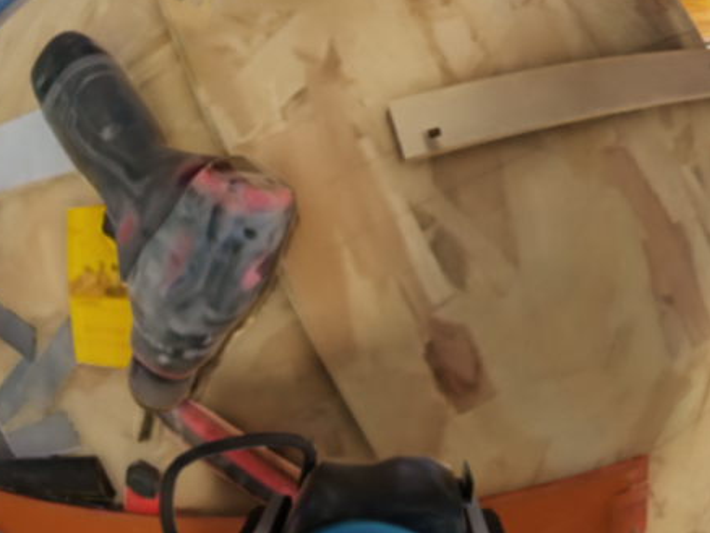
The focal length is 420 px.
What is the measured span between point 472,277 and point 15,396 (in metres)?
0.363

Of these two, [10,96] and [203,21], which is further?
[10,96]

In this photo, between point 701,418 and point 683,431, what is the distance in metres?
0.016

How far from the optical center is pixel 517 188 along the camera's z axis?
0.207m

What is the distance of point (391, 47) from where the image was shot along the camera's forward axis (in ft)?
0.686

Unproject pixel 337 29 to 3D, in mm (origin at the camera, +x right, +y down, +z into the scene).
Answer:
(-12, -132, 211)

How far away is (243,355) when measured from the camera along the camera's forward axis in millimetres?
242

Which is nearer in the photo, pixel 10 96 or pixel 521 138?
pixel 521 138

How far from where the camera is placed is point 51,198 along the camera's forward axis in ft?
0.813

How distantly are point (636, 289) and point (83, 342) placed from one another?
1.123 feet

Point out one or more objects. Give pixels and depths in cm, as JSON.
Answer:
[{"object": "pale wooden strip", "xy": [660, 76], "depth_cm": 18.2}]

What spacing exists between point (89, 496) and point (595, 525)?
0.365m

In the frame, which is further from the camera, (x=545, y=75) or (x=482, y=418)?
(x=482, y=418)

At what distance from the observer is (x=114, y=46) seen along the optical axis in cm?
23.6

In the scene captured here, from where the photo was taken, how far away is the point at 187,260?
0.172 metres

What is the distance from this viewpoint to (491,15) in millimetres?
202

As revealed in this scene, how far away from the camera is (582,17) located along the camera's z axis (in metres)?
0.196

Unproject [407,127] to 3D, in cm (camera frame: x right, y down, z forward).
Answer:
(2.5, -6.8, 19.9)
